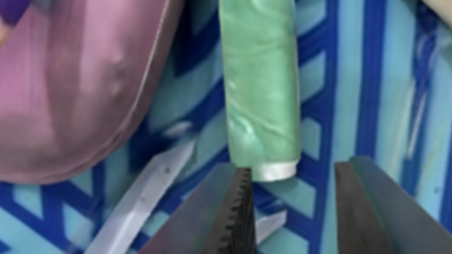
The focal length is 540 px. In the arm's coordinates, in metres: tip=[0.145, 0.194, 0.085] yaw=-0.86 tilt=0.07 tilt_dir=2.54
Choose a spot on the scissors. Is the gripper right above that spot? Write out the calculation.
Scissors: at (137, 196)
Spot straight below the gripper: (306, 147)
Error right in the picture ≈ -0.055 m
Error up in the picture ≈ -0.013 m
Picture right, in the arm's axes = (cos(yaw), sin(yaw)) = (cos(-0.86), sin(-0.86)) = (0.652, -0.758)
Picture up, in the arm's axes = (-sin(yaw), cos(yaw)) = (0.758, 0.652)
Move = error right × picture right + error up × picture up = -0.055 × (0.652, -0.758) + (-0.013) × (0.758, 0.652) = (-0.046, 0.033) m
Target = tip + move = (0.145, 0.194) + (-0.046, 0.033) = (0.099, 0.227) m
Distance to move = √((-0.046)² + 0.033²) = 0.057 m
Lined up (within 0.02 m)? 0.057 ≥ 0.02, so no
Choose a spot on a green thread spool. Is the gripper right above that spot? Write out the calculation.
Green thread spool: at (268, 68)
Spot straight below the gripper: (306, 147)
Error right in the picture ≈ -0.009 m
Error up in the picture ≈ 0.026 m
Picture right, in the arm's axes = (cos(yaw), sin(yaw)) = (cos(-0.86), sin(-0.86)) = (0.652, -0.758)
Picture up, in the arm's axes = (-sin(yaw), cos(yaw)) = (0.758, 0.652)
Move = error right × picture right + error up × picture up = -0.009 × (0.652, -0.758) + 0.026 × (0.758, 0.652) = (0.014, 0.024) m
Target = tip + move = (0.145, 0.194) + (0.014, 0.024) = (0.159, 0.218) m
Distance to move = √(0.014² + 0.024²) = 0.028 m
Lined up (within 0.02 m)? 0.028 ≥ 0.02, so no
